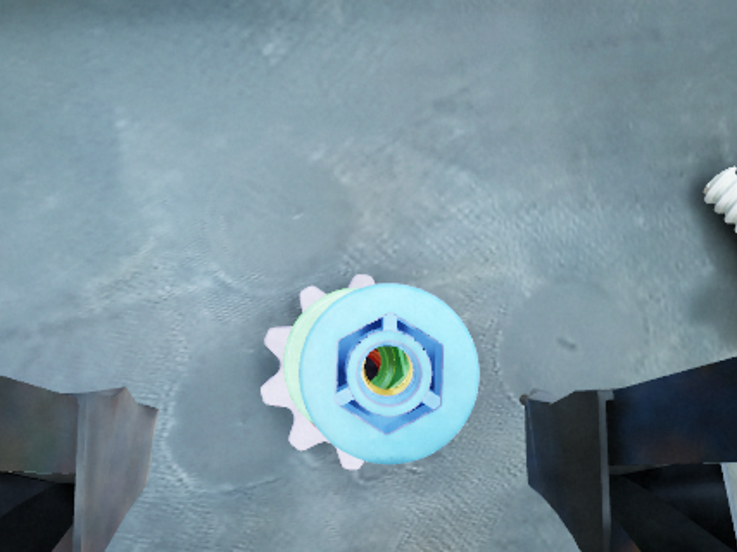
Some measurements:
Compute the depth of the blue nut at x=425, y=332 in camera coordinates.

14.3cm

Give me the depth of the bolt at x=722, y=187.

21.3cm

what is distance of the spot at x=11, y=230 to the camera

21.5cm

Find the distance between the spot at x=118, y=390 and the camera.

10.3cm

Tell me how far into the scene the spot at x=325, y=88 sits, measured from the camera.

22.0cm

